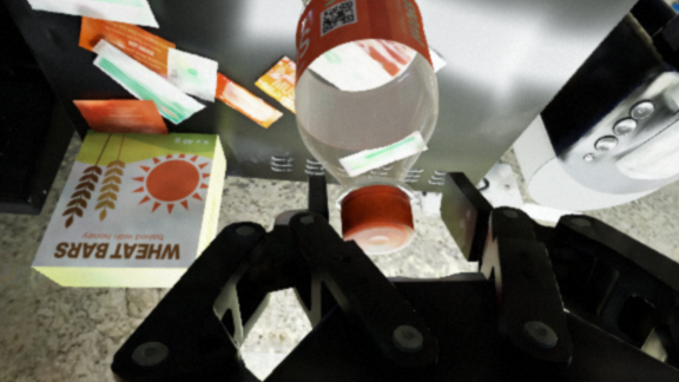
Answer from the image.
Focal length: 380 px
Sideways move to line up with the sachet near (171, 94), please. I need it in centimeters. A rough figure will do. Count right as positive.
Answer:
-16
How much more must the gripper move forward for its fingers to be level with the sachet near (171, 94)? I need it in centimeters. A rough figure will do.
Answer:
22
Suppose you drive the end effector forward by 10 cm. Would you still come up short of the spot at pixel (466, 125)? (yes/no)
Answer:
yes
From this vantage point, how far off is the spot at pixel (607, 126)? I need it in centimeters. A rough figure will do.
Answer:
41
how far left-right is the spot at pixel (466, 125) relative to the hand
I need it in centimeters. A rough figure will do. Positive means right.
Answer:
13
How far laterally do the gripper fingers have to travel to be aligned with the spot at pixel (607, 126)? I need it in centimeters. A rough figure will do. Positive means right.
Answer:
28
